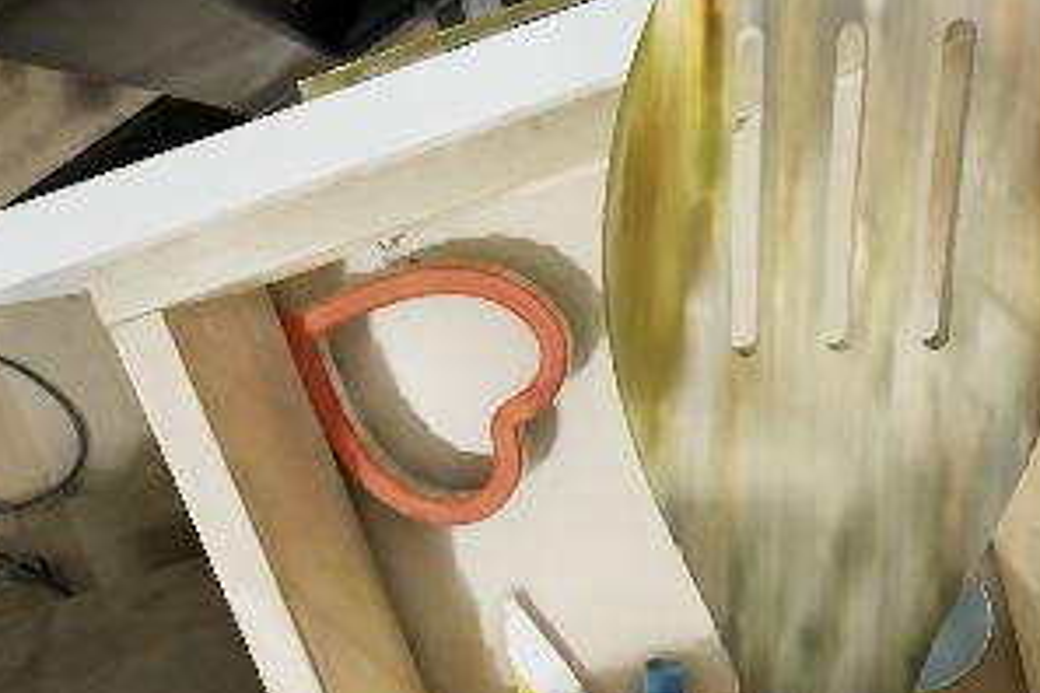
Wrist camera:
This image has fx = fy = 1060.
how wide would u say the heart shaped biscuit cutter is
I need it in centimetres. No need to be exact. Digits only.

10

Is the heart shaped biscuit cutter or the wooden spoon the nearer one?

wooden spoon

